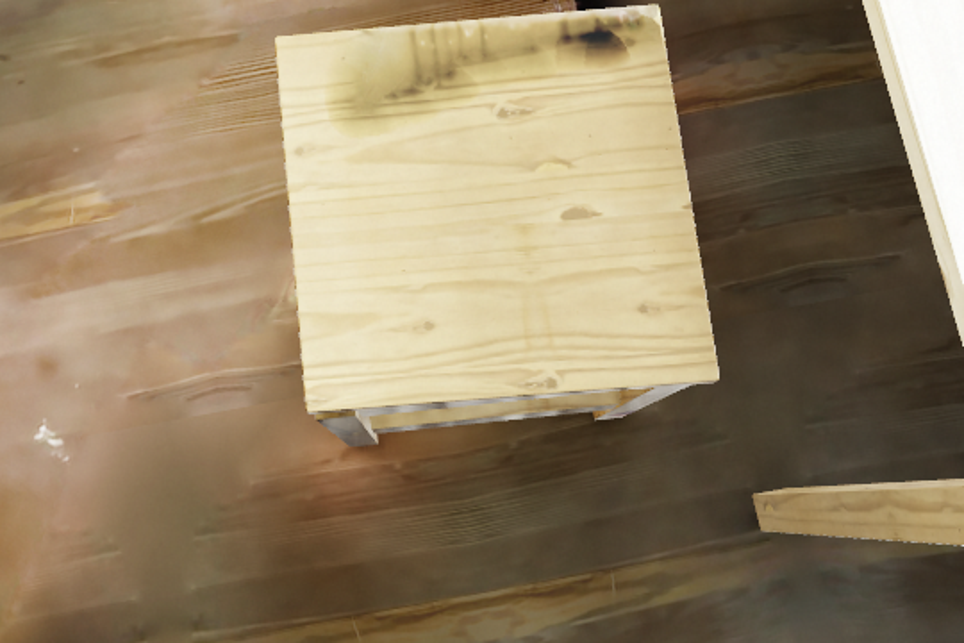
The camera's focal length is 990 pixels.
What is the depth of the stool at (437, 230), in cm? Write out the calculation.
True span ≈ 39.1 cm
Opposite edges: (291, 243), (692, 208)
Apparent span = √((692 − 291)² + (243 − 208)²) = 403 px
Depth = focal length × true span / apparent span = 990 × 39.1 / 403 = 96.1 cm
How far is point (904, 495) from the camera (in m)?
0.922
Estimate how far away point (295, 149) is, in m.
0.988
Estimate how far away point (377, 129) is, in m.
0.989
